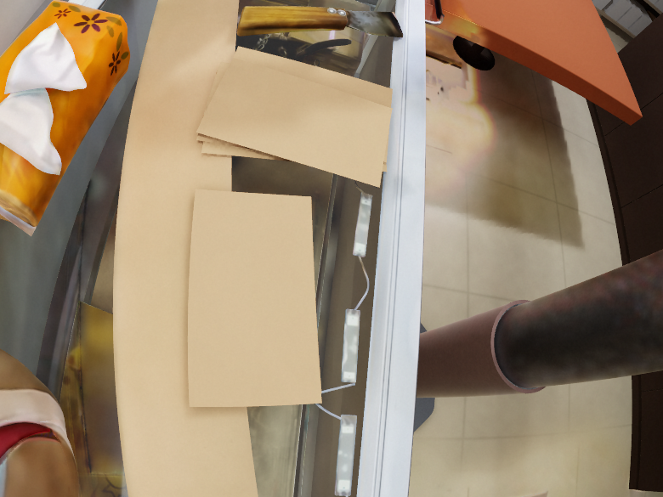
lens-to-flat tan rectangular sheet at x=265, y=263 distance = 346 mm.
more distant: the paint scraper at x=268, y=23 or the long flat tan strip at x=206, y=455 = The paint scraper.
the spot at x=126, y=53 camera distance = 348 mm.
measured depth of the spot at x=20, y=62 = 241 mm.
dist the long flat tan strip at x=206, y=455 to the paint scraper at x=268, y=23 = 448 mm.
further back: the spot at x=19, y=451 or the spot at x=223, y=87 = The spot at x=223, y=87.
